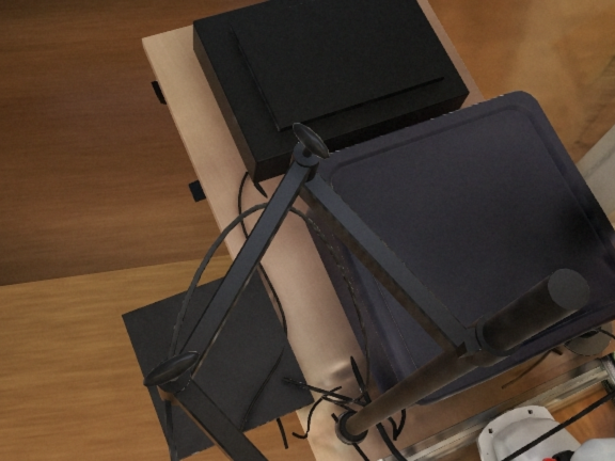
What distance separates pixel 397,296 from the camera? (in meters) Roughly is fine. I'd estimate 0.6m.
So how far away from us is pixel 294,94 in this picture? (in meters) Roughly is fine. Looks like 1.3m.
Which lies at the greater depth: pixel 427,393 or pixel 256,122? The more distant is pixel 256,122.
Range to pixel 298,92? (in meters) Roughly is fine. I'd say 1.3m.
